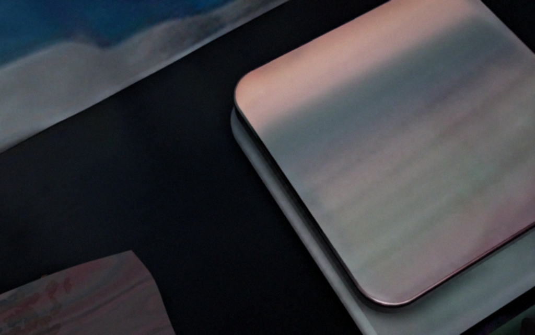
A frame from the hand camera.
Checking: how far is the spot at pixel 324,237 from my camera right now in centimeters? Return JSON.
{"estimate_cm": 24.9}
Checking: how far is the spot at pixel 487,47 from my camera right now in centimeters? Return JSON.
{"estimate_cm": 28.7}
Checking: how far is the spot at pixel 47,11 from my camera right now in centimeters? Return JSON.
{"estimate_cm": 27.0}
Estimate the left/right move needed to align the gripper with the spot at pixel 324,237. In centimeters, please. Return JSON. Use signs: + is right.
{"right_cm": 2.5}
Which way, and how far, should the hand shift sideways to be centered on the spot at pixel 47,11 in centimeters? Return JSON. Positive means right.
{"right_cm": -9.0}
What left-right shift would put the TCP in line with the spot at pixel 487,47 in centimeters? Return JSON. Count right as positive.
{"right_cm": 10.3}
